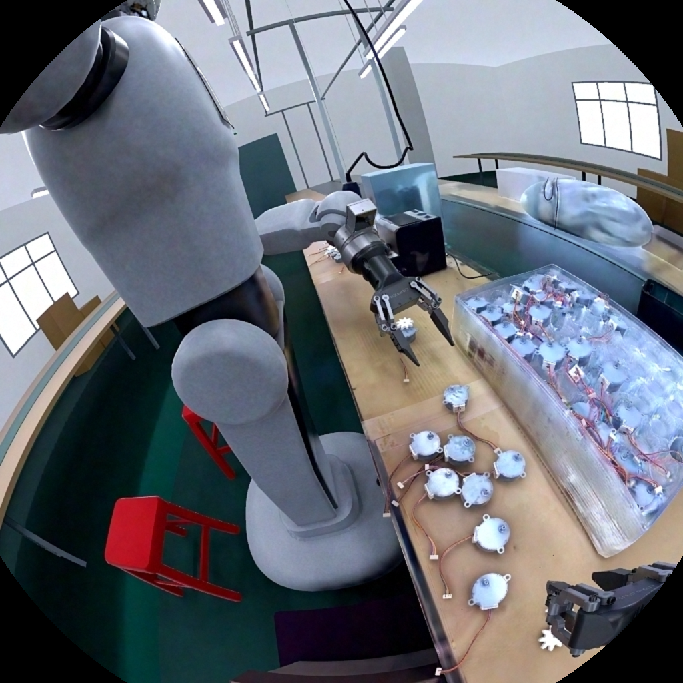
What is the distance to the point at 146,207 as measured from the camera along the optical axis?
199 mm

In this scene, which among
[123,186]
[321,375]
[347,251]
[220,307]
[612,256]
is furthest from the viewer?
[321,375]

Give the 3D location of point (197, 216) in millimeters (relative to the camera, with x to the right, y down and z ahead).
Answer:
(-140, -122, 227)

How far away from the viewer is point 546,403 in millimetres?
253

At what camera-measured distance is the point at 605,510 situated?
0.147m

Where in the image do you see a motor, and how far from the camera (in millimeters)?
[555,357], 267 millimeters

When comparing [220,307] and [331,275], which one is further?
[331,275]

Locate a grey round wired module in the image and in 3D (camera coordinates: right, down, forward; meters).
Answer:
[457, 399], at (0.164, 0.082, 0.362)

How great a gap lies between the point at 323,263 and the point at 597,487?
96.3 centimetres

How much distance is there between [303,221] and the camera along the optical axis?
0.490 metres

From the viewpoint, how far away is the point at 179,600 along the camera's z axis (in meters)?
0.689

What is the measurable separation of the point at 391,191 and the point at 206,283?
0.629m

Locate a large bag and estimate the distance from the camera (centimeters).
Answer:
(606, 210), 52.8 centimeters

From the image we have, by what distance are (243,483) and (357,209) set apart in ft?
4.224

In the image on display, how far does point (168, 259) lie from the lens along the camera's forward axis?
23.9 centimetres

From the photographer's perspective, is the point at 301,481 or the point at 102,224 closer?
the point at 102,224

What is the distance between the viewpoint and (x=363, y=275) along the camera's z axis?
43.7 cm

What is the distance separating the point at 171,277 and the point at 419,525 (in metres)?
0.383

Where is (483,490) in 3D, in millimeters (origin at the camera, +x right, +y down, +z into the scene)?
(159, 166, 251)

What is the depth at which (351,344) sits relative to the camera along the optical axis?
21.88 inches
